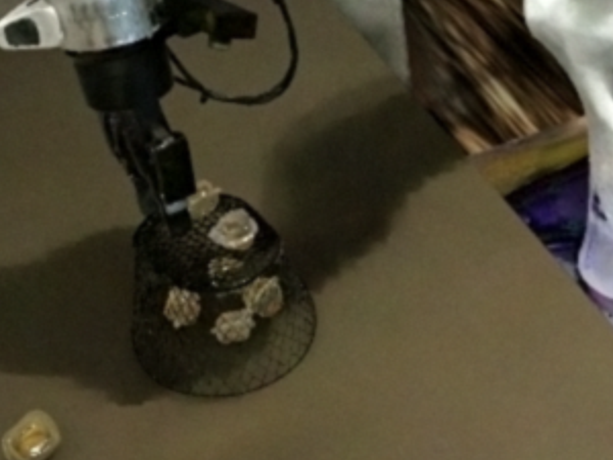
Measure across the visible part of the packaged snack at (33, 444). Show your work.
True span ≈ 4.0 cm
Edges: (16, 425), (45, 457)
Apparent span = √((45 - 16)² + (457 - 425)²) = 43 px
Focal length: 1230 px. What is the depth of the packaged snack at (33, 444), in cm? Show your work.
Distance from the camera = focal length · true span / apparent span = 1230 · 4.0 / 43 = 114.4 cm
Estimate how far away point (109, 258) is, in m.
1.31
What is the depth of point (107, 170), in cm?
143.6
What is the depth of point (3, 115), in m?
1.55
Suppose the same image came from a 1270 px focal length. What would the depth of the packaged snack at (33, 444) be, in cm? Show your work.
Distance from the camera = focal length · true span / apparent span = 1270 · 4.0 / 43 = 118.1 cm
